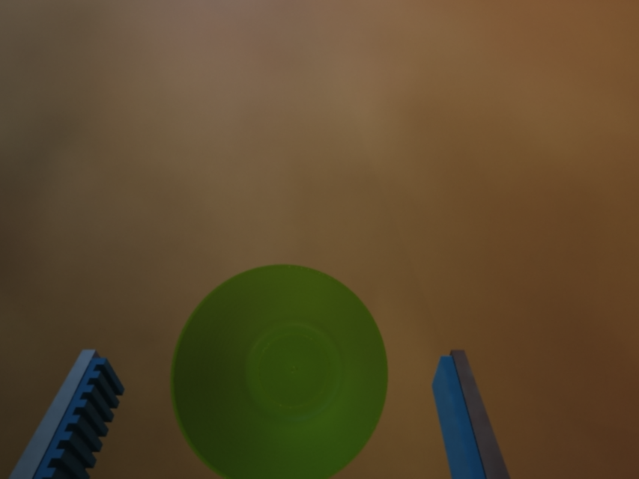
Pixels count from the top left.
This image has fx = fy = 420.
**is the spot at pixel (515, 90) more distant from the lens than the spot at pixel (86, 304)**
Yes

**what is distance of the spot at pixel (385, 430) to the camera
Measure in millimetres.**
214 millimeters

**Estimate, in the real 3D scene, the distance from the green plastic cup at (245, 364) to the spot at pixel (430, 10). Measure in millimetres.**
269 millimeters

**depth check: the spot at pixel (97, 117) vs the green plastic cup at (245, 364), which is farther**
The spot at pixel (97, 117)

